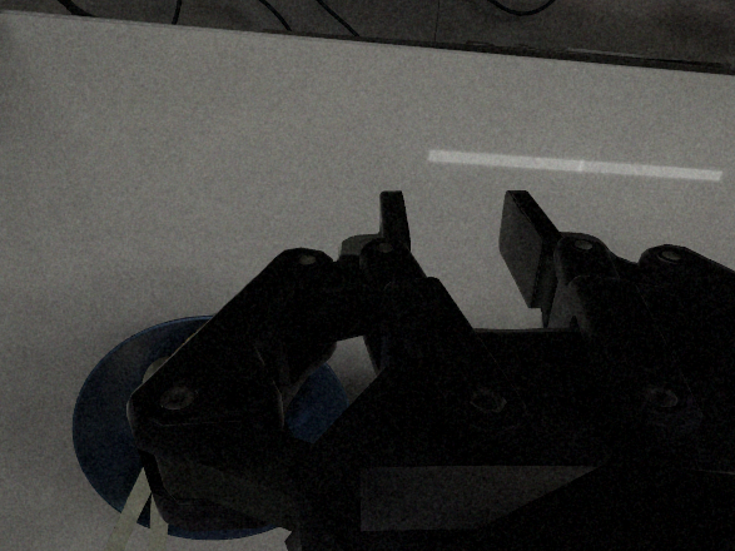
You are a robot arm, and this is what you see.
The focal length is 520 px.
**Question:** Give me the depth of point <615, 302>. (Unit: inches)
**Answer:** 3.9 inches

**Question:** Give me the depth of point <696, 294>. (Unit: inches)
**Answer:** 4.5 inches

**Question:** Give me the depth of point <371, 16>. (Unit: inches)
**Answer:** 43.0 inches

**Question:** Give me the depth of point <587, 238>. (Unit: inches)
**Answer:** 5.1 inches

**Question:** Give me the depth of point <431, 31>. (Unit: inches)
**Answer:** 44.1 inches

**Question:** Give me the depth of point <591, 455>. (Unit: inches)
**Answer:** 3.0 inches

